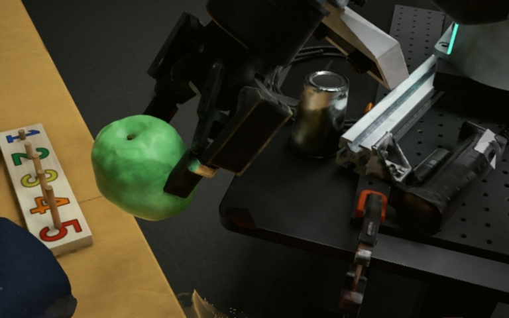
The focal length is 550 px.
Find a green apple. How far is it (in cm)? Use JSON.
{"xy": [148, 148], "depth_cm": 39.4}
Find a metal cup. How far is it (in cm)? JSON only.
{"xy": [317, 109], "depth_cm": 63.9}
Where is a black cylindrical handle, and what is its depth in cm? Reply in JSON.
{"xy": [441, 177], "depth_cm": 56.8}
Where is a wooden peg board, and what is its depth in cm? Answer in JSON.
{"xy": [40, 214], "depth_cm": 56.1}
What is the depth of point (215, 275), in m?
1.48
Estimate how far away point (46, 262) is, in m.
0.34
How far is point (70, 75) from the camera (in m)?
2.26
